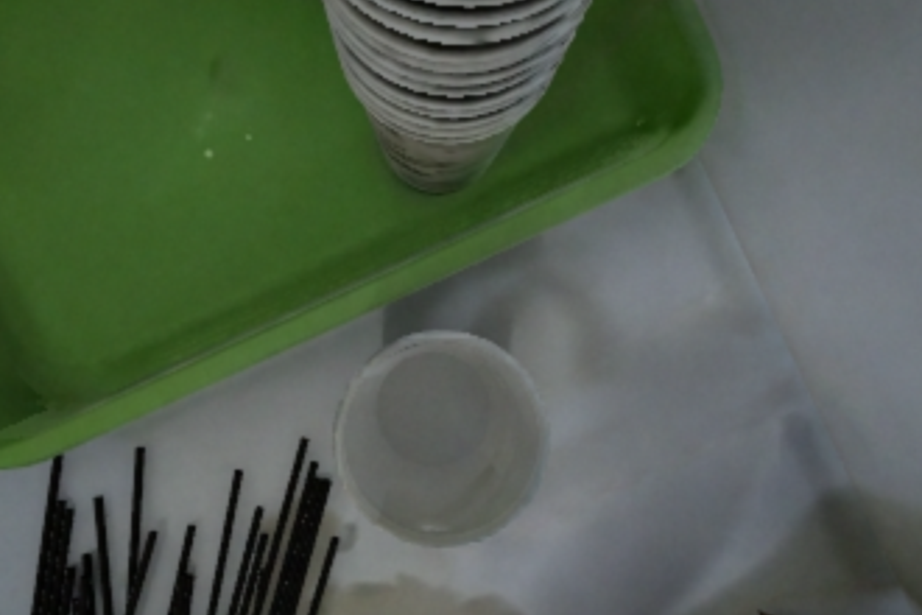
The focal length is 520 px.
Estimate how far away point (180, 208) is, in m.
0.25
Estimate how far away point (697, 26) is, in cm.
21.2
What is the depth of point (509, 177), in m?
0.25
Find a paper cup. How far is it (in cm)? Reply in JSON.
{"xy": [440, 401], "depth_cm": 24.8}
